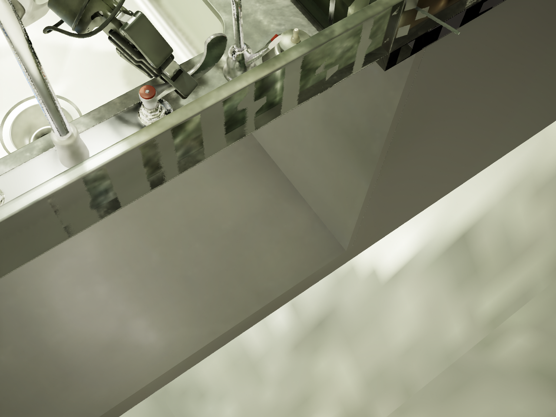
What's the range from the camera to the faucet spout at (16, 30)? Reply in plain English.
From where the picture was taken, the faucet spout at (16, 30) is about 21.8 inches away.
Determine whether the faucet handle at (216, 41) is located at a distance greater than 13 inches from the camera. True or false?
True.
What's the camera's distance to pixel (6, 174)? Reply in plain English.
Relative to the camera, pixel (6, 174) sits at a depth of 29.1 inches.
Distance of pixel (116, 84) from the lens? Reply in plain English.
From the viewpoint of this photo, pixel (116, 84) is 39.5 inches away.
please estimate depth for pixel (2, 191)
Reply in plain English.
In camera coordinates, pixel (2, 191) has a depth of 28.7 inches.
Is pixel (246, 47) nearer to the camera than pixel (198, 48), or the other way round? Reply in plain English.
Of the two, pixel (198, 48) and pixel (246, 47), the one nearest the camera is pixel (246, 47).
What's the distance from my viewpoint to pixel (141, 75)? Reply in plain English.
Pixel (141, 75) sits 39.8 inches from the camera.
